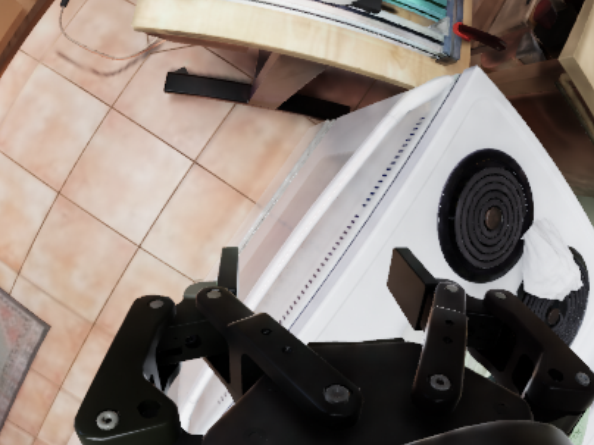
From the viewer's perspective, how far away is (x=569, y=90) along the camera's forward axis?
602 millimetres

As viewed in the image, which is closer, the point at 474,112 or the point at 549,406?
the point at 549,406

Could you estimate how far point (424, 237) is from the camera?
1.554 ft

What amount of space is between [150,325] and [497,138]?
530 mm

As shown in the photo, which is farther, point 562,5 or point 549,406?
point 562,5

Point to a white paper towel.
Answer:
[552,281]

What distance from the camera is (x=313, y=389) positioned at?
7.5 centimetres

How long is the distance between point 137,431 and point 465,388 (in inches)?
3.11

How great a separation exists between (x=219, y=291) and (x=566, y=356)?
0.372 feet

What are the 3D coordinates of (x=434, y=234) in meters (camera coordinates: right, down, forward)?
(0.181, 0.013, 0.477)

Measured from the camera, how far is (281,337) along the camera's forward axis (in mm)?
92

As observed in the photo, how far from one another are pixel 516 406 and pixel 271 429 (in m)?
0.062

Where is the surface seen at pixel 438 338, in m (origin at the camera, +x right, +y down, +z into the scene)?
(0.038, 0.030, 0.094)

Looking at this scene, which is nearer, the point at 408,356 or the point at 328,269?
the point at 408,356

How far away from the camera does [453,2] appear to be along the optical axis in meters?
0.581

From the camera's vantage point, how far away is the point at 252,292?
19.78 inches

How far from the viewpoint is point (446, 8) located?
582 mm

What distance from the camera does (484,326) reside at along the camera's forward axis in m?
0.127
